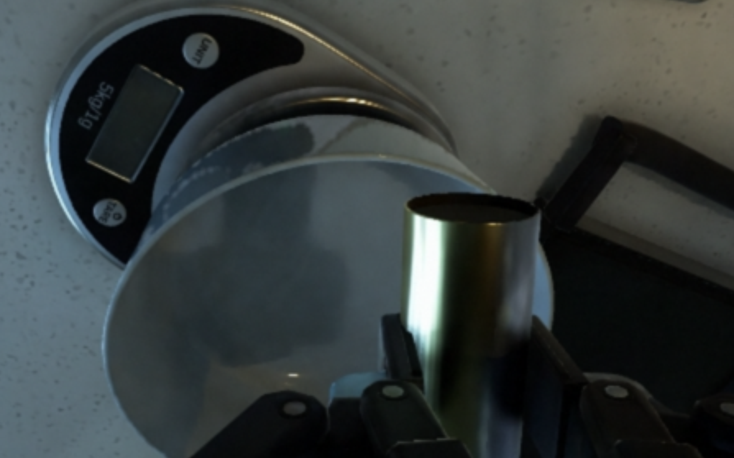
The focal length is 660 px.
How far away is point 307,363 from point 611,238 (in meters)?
0.177

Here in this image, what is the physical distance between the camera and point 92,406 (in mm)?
398

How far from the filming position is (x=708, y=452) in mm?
118

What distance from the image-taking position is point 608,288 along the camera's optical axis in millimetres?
397

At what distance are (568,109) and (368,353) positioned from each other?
165 mm

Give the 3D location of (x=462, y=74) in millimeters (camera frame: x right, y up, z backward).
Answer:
(46, 76, -324)

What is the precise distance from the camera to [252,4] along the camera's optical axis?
0.267 m

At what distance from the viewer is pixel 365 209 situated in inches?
11.94

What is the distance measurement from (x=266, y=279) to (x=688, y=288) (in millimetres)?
262

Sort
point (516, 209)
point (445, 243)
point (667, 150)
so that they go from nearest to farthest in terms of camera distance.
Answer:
1. point (445, 243)
2. point (516, 209)
3. point (667, 150)

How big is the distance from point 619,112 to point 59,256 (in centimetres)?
30.4

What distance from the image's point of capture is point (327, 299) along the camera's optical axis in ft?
1.078

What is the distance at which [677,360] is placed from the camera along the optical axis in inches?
17.42

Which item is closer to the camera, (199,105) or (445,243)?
(445,243)

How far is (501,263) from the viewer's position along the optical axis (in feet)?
0.464

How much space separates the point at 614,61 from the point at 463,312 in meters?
0.240

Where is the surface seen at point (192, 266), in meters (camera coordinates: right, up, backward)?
(-0.081, -0.018, -0.303)

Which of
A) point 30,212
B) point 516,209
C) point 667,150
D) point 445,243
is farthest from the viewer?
point 667,150

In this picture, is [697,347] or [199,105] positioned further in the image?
[697,347]

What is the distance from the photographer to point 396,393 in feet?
0.400

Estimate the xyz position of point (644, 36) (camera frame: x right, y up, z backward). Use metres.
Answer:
(0.136, 0.095, -0.331)

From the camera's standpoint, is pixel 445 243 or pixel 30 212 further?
pixel 30 212

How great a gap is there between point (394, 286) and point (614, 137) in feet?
0.424
